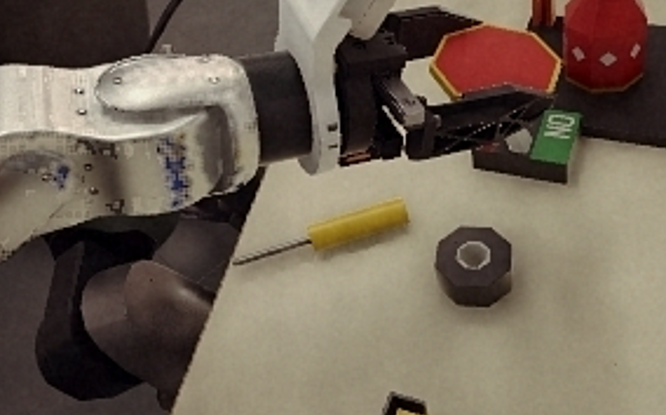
measured depth of the weight near x=493, y=280: 44.9 cm
proximity winner point x=123, y=226 vs point x=491, y=305: point x=491, y=305
estimated depth of point x=456, y=388: 43.3 cm
estimated depth of point x=631, y=179: 50.5 cm
camera depth of the red octagonal vessel near x=606, y=64: 53.0 cm
sensor-to-point x=1, y=22 distance: 45.9 cm
depth to point x=641, y=179: 50.3 cm
point x=66, y=24 distance from viewpoint: 50.3 cm
